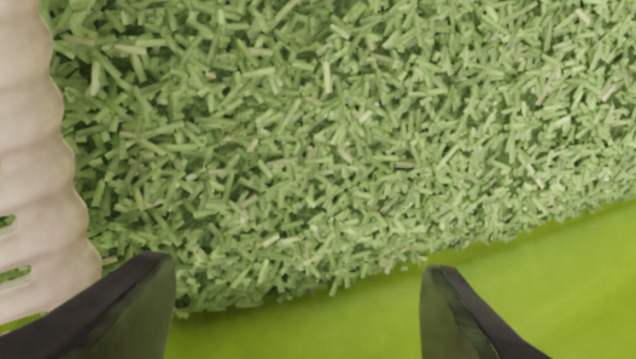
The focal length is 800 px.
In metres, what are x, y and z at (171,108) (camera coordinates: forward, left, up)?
(0.230, 0.042, 0.020)

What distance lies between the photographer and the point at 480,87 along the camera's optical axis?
10.39 inches

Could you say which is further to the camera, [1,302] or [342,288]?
[342,288]

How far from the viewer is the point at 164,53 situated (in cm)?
22.2

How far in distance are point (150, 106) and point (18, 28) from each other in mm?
84

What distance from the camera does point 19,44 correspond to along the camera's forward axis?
0.457 feet

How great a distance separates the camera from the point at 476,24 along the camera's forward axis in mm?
253

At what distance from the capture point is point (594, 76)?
27.8 centimetres

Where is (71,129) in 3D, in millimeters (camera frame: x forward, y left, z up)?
(222, 67, 14)

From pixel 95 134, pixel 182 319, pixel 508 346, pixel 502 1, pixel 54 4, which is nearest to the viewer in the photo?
pixel 508 346

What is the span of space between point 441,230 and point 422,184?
3.4 cm

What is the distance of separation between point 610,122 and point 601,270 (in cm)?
5.9

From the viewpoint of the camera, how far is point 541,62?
0.880ft

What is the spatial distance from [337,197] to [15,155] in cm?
13.2

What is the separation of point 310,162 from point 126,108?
0.059m

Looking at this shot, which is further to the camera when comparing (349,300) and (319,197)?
(349,300)

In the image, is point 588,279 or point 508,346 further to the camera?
point 588,279

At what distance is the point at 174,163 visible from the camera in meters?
0.238

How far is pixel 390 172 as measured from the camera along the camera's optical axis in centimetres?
26.6

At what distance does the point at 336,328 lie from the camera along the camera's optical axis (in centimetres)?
28.9

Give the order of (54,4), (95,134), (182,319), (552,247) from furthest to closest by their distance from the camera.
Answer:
(552,247) > (182,319) > (95,134) > (54,4)

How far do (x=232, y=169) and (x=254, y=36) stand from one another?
43 mm

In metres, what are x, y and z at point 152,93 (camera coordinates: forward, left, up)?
(0.224, 0.046, 0.024)
